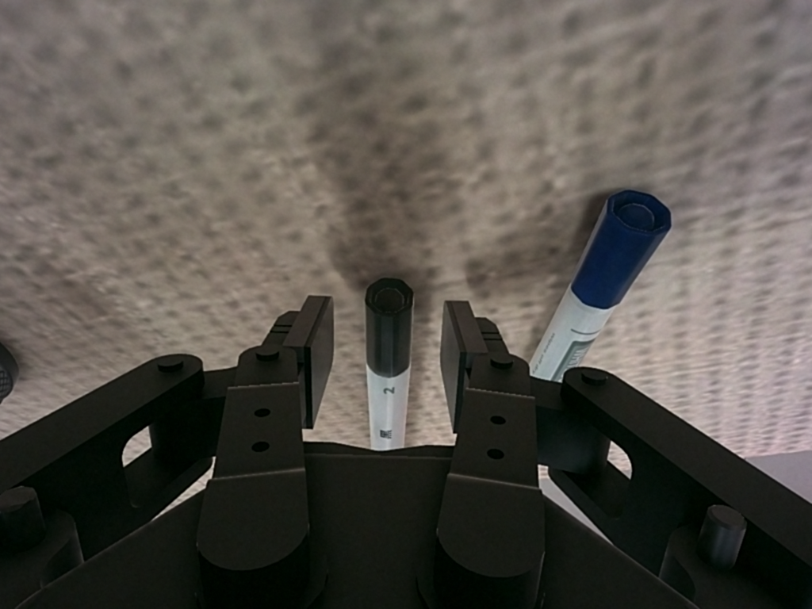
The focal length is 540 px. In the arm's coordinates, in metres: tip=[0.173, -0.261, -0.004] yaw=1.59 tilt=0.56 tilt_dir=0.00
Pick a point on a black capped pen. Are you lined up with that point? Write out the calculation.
Black capped pen: at (381, 415)
Going straight down, the gripper lands at: (388, 323)
Gap right in the image ≈ -0.001 m
Gap up in the image ≈ -0.062 m
Image right, in the arm's axes = (cos(yaw), sin(yaw)) = (cos(1.59), sin(1.59)) = (-0.019, 1.000)
Image up, in the arm's axes = (-sin(yaw), cos(yaw)) = (-1.000, -0.019)
Move = gap right * image right + gap up * image up = -0.001 * (-0.019, 1.000) + (-0.062) * (-1.000, -0.019) = (0.062, 0.000) m
Goal = tip + move = (0.173, -0.261) + (0.062, 0.000) = (0.235, -0.261) m
Distance to move = sqrt(0.062^2 + 0.000^2) = 0.062 m
Lined up (within 0.02 m)? 0.062 >= 0.02, so no
